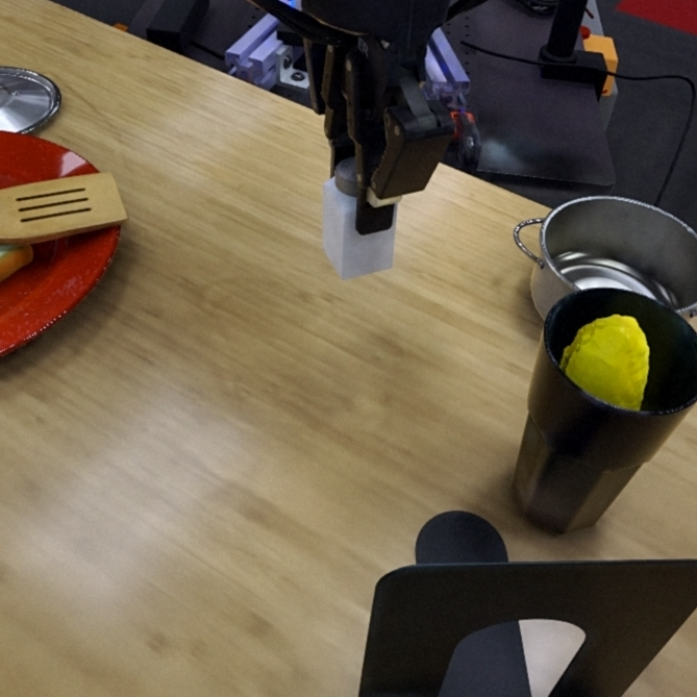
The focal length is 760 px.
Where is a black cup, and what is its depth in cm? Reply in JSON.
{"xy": [571, 480], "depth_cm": 37.9}
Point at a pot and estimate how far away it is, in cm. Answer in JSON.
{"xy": [641, 253], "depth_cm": 57.7}
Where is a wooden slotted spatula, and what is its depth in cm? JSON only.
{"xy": [67, 218], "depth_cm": 51.8}
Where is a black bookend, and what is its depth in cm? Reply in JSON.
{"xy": [440, 606], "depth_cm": 26.0}
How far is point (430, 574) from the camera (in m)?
0.243
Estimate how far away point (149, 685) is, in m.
0.347
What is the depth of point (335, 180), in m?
0.436
